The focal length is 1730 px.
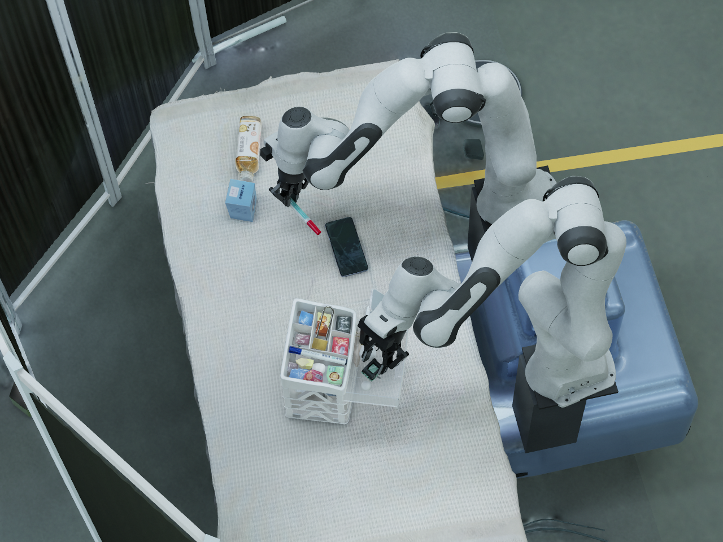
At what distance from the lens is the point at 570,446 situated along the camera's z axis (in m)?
4.691

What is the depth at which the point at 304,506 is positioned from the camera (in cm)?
418.9

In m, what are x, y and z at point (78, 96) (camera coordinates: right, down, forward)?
(-0.793, -0.489, 4.853)

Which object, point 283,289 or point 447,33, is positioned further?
point 283,289

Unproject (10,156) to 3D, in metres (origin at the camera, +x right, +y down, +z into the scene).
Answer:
(-0.949, -0.311, 4.676)

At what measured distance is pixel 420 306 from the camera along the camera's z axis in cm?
395.5

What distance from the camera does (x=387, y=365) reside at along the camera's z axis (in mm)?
4118

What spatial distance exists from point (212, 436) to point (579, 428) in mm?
966

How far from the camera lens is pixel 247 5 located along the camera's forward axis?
216.51 inches

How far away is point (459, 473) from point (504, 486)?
0.374 feet

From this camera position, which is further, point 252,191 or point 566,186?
point 252,191

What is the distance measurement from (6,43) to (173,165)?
55.6cm

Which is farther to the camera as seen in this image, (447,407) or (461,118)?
(447,407)

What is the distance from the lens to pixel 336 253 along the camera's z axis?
176.85 inches

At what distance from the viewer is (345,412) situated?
4223 mm

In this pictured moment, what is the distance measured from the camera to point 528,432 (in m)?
4.472

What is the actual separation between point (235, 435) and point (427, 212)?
31.15 inches
